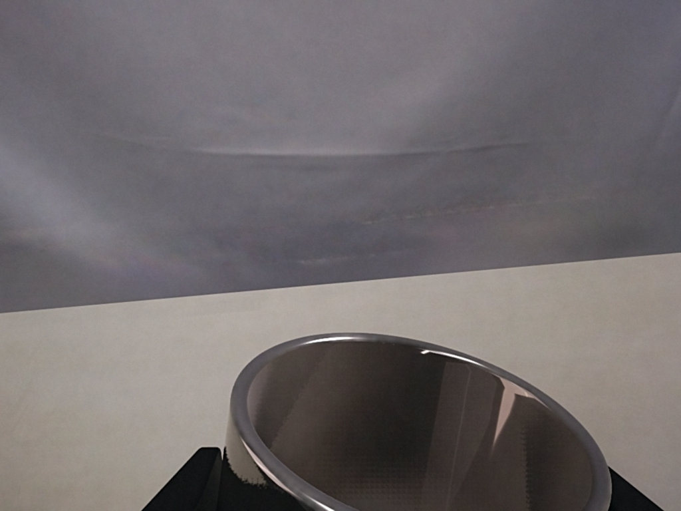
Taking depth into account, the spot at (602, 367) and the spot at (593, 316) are 3.2 cm apart.
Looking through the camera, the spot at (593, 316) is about 30.8 cm away.
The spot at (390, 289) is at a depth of 34.4 cm.
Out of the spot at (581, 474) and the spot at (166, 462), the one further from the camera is the spot at (166, 462).
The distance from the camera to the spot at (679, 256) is 32.4 cm.
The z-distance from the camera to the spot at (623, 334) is 29.8 cm.
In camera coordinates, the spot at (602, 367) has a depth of 28.8 cm.
